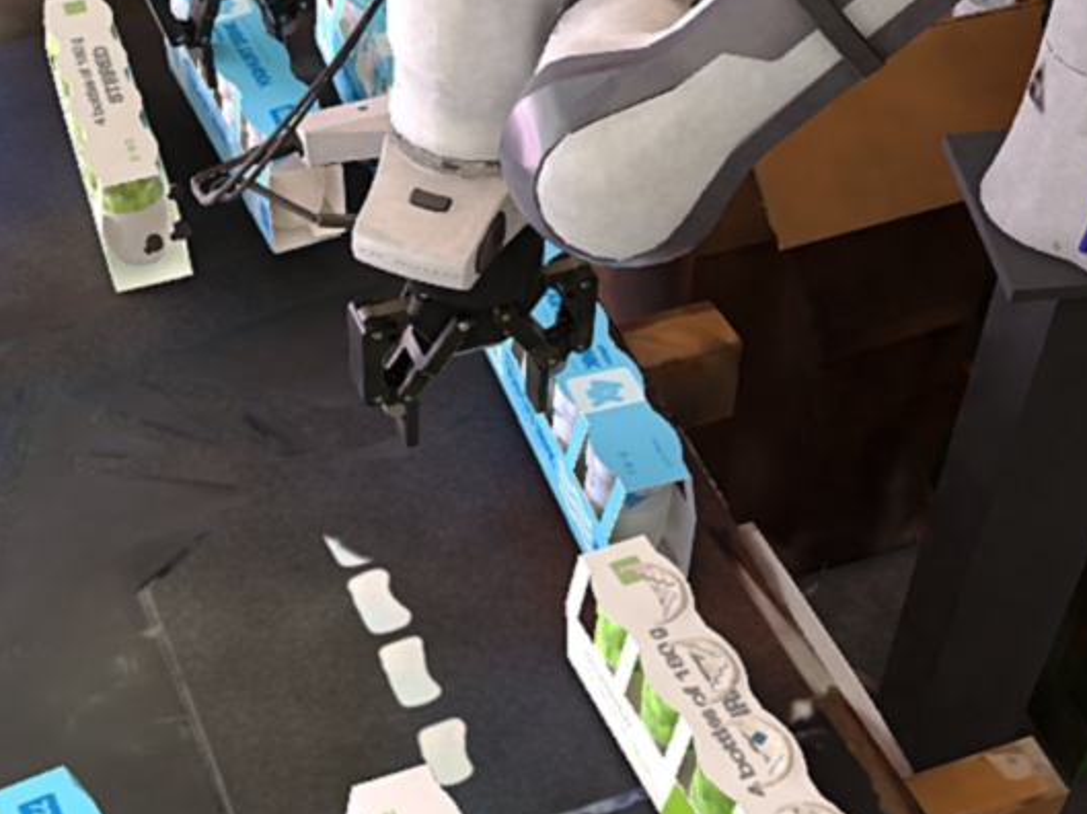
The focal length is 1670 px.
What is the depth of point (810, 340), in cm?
179.4
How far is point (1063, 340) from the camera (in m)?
1.363
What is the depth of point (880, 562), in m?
2.138
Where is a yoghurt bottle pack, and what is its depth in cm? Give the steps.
Location: (103, 66)
Edge pixels: (74, 149), (149, 127)
Size in pixels = √((149 − 74)² + (149 − 127)²) = 78 px
Real size ≈ 6.5 cm
Distance = focal length × real size / size in pixels = 1670 × 6.5 / 78 = 139.2 cm
